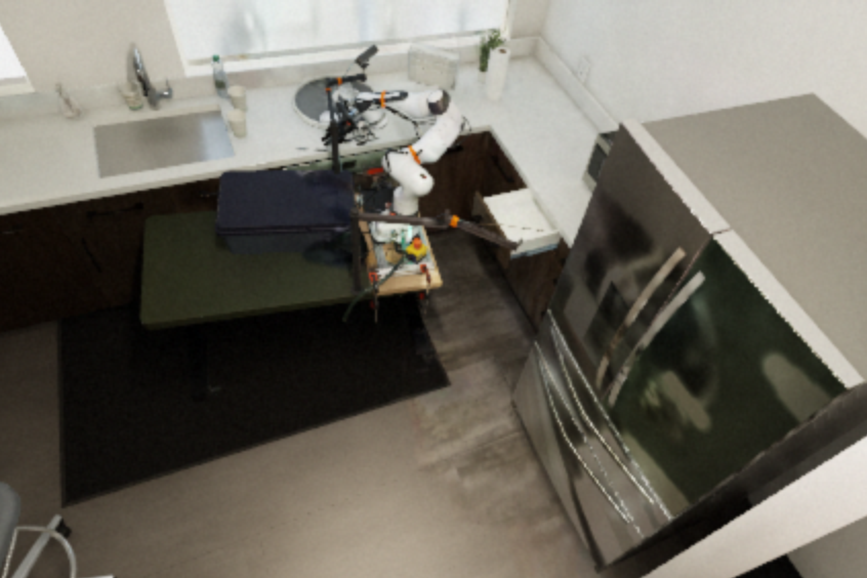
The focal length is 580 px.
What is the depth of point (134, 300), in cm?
303.2
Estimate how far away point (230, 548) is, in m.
2.48
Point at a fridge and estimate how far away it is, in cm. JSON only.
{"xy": [773, 158], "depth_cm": 168.9}
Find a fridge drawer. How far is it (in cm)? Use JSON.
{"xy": [620, 466], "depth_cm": 207.5}
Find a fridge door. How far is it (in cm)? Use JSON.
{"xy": [661, 238], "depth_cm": 160.4}
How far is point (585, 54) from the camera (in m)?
3.21
